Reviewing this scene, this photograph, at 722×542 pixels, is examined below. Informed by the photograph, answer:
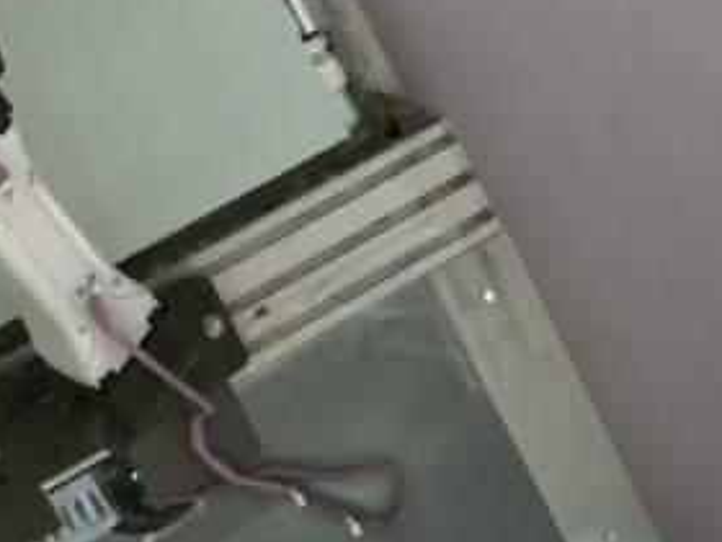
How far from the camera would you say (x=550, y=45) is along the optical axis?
1.328 metres

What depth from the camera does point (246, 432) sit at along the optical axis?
1.407 metres

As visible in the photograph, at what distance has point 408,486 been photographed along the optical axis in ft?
4.758

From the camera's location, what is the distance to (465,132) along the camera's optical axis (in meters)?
1.478

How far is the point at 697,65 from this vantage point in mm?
1207

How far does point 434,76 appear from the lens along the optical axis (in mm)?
1477

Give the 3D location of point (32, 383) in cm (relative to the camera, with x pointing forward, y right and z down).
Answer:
(133.2, -21.0, 7.2)

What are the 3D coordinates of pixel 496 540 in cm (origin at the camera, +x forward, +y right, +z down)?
(147.1, 9.3, 18.6)

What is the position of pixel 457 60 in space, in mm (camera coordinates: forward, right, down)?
(1438, 65, -143)

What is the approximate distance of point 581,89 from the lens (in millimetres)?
1322

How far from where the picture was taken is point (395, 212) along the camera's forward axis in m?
1.476

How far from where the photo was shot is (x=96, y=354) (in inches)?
46.63
